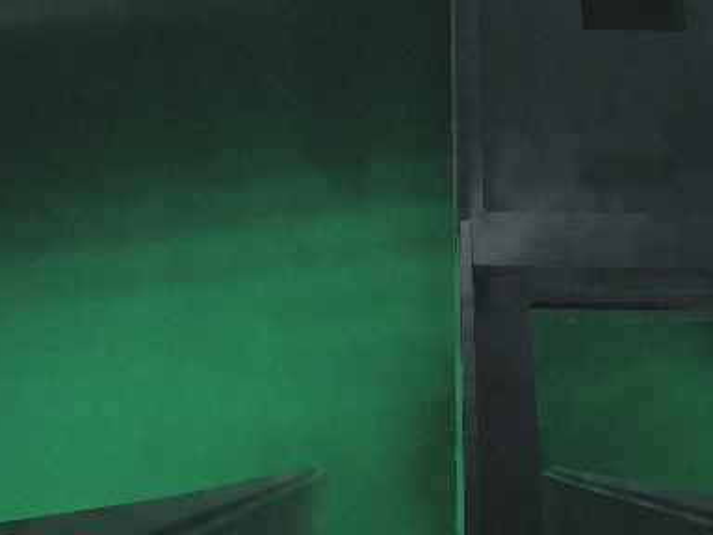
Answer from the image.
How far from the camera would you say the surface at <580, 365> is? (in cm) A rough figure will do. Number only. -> 12
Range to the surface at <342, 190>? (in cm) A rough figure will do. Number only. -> 13
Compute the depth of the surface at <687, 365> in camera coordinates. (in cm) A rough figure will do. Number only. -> 11
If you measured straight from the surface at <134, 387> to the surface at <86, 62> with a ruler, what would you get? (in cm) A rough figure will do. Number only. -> 5
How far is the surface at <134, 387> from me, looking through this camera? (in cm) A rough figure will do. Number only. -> 12
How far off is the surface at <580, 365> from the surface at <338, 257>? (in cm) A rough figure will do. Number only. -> 4
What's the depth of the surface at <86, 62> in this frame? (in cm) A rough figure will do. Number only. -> 13
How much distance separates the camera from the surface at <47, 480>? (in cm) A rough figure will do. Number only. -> 12
